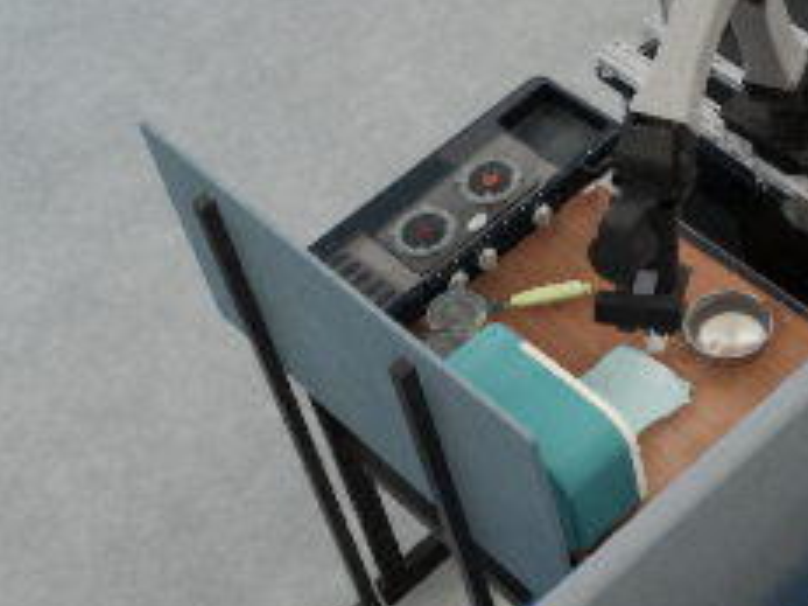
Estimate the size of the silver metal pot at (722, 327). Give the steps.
Actual size ≈ 9.8 cm
Opposite edges: (686, 329), (772, 329)
Size in the image = 772 − 686 = 86 px
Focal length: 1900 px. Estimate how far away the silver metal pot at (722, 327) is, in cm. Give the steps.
Distance from the camera = focal length × actual size ÷ size in the image = 1900 × 9.8 ÷ 86 = 216.5 cm
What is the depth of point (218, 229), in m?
2.235
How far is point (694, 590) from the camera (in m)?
1.888
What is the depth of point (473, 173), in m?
2.384
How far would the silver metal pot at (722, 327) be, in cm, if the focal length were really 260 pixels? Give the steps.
Distance from the camera = focal length × actual size ÷ size in the image = 260 × 9.8 ÷ 86 = 29.6 cm
